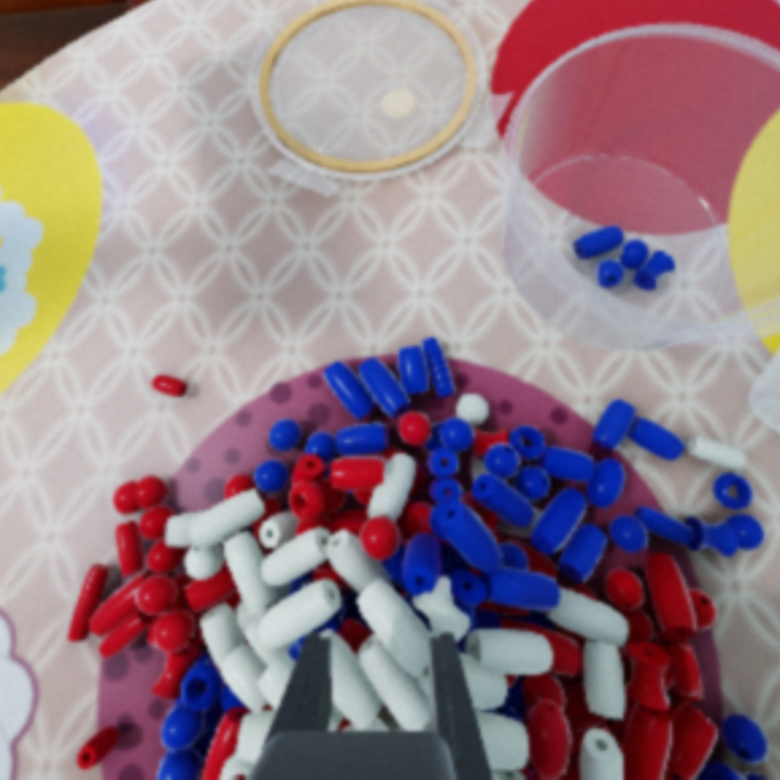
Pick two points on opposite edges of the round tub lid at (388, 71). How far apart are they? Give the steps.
Physical size ≈ 15.7 cm
Endpoints: (256, 114), (480, 42)
Apparent size = √((480 − 256)² + (114 − 42)²) = 235 px
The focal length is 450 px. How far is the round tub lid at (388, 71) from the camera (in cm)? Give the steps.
Distance = focal length × physical size / apparent size = 450 × 15.7 / 235 = 30.1 cm
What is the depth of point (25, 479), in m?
0.238
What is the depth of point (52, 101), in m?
0.304
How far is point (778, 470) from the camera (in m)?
0.225
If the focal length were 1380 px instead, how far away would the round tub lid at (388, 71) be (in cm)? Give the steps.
Distance = focal length × physical size / apparent size = 1380 × 15.7 / 235 = 92.2 cm
